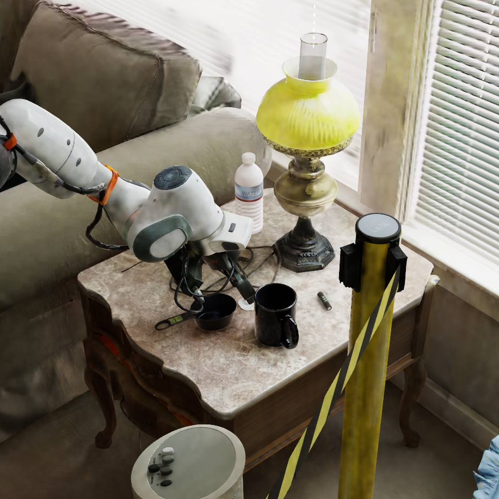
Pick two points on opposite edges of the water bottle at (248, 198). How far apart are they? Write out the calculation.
Real size: about 6.2 cm
Edge pixels: (235, 198), (262, 198)
Size in pixels = 262 - 235 = 27 px
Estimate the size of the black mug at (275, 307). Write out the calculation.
Real size: about 12.5 cm
Edge pixels: (275, 282), (277, 347)
Size in pixels = sqrt((277 - 275)^2 + (347 - 282)^2) = 65 px
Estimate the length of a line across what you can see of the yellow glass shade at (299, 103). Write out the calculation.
Real size: about 19.0 cm
Edge pixels: (260, 102), (358, 106)
Size in pixels = sqrt((358 - 260)^2 + (106 - 102)^2) = 98 px
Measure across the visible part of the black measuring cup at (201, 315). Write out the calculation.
Real size: about 17.4 cm
Edge pixels: (155, 328), (236, 307)
Size in pixels = sqrt((236 - 155)^2 + (328 - 307)^2) = 84 px
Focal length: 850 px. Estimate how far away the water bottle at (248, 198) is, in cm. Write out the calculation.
Distance from the camera = focal length * real size / size in pixels = 850 * 6.2 / 27 = 195.2 cm
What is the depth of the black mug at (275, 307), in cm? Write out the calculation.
Distance from the camera = focal length * real size / size in pixels = 850 * 12.5 / 65 = 163.5 cm
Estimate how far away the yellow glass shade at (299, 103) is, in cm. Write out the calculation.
Distance from the camera = focal length * real size / size in pixels = 850 * 19.0 / 98 = 164.8 cm
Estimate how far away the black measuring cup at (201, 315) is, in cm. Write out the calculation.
Distance from the camera = focal length * real size / size in pixels = 850 * 17.4 / 84 = 176.1 cm
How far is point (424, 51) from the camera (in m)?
1.788
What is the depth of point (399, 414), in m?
2.104
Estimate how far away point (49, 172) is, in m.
1.301
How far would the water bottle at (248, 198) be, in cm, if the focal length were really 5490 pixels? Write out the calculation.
Distance from the camera = focal length * real size / size in pixels = 5490 * 6.2 / 27 = 1260.7 cm
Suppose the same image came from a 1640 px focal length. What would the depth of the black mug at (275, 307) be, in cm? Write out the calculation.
Distance from the camera = focal length * real size / size in pixels = 1640 * 12.5 / 65 = 315.4 cm
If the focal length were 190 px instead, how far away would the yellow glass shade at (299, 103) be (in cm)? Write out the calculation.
Distance from the camera = focal length * real size / size in pixels = 190 * 19.0 / 98 = 36.8 cm
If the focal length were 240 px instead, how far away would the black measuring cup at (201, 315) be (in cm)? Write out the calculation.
Distance from the camera = focal length * real size / size in pixels = 240 * 17.4 / 84 = 49.7 cm
